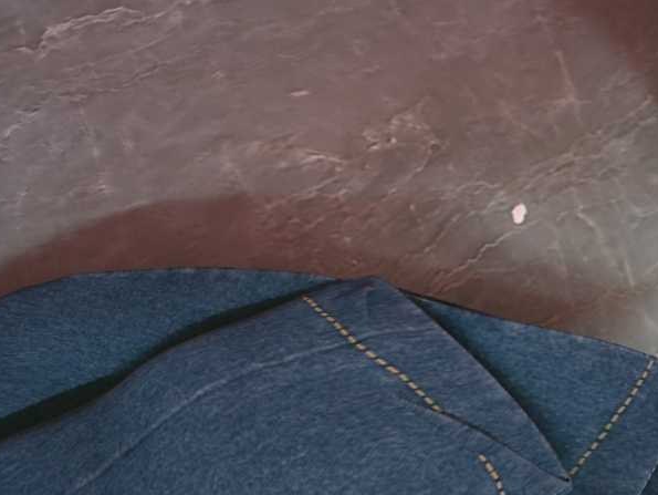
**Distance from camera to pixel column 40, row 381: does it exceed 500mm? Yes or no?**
No.

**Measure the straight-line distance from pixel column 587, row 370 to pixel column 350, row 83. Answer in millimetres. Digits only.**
147

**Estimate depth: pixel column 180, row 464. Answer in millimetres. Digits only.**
187

